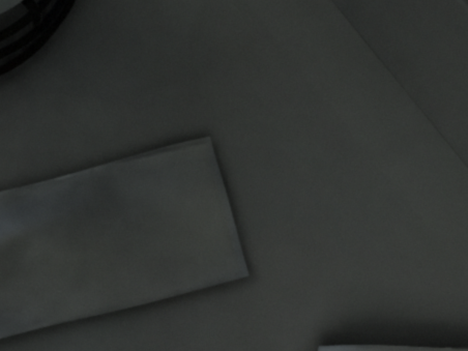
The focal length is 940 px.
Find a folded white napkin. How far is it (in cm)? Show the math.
Location: (76, 242)
Edge pixels: (31, 184), (67, 321)
Size in pixels = √((67 − 31)² + (321 − 184)²) = 142 px
Real size ≈ 8.0 cm
Depth = focal length × real size / size in pixels = 940 × 8.0 / 142 = 53.0 cm
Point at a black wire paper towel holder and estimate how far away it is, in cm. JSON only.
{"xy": [35, 20], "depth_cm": 51.6}
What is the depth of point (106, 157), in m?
0.541
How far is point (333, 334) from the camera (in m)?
0.545
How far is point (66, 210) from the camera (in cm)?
52.0
